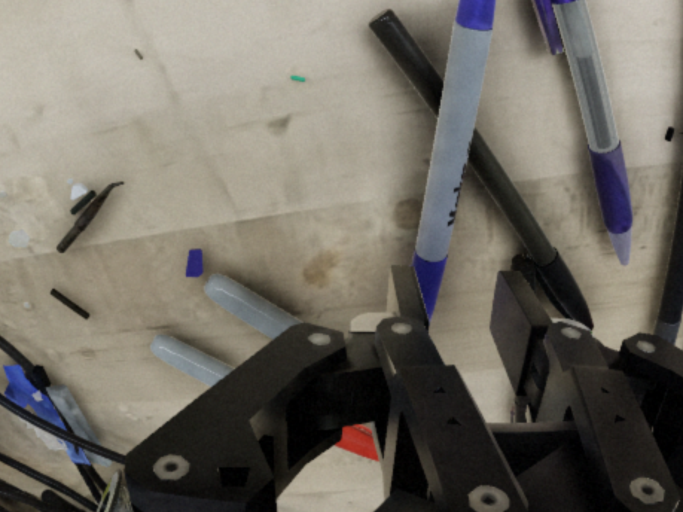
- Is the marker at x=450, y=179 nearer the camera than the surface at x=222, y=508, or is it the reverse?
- The surface at x=222, y=508
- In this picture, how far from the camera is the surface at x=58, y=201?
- Roughly 19.5 cm
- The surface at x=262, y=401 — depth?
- Roughly 9.8 cm
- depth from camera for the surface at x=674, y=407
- Roughly 11.5 cm
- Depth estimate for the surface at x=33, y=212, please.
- Roughly 19.9 cm
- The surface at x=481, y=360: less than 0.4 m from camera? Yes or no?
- Yes
